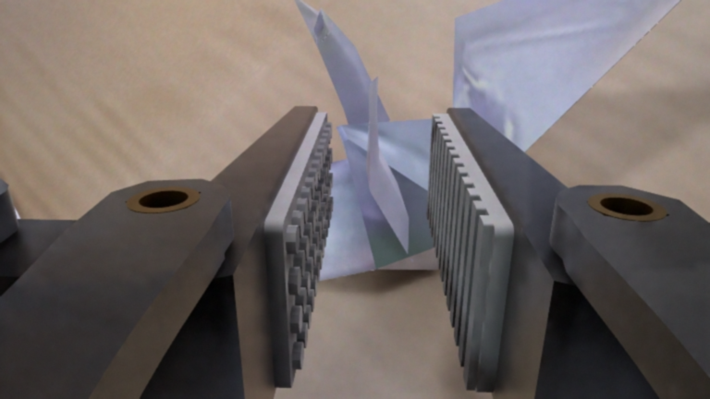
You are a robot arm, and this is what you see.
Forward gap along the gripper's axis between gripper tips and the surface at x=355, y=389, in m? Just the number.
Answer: 0.029
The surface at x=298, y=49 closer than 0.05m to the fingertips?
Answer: no
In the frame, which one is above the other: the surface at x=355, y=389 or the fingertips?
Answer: the fingertips
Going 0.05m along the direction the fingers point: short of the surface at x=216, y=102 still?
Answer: yes
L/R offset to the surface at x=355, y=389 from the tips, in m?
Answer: 0.006 left
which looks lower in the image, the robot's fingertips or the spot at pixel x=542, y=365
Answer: the spot at pixel x=542, y=365
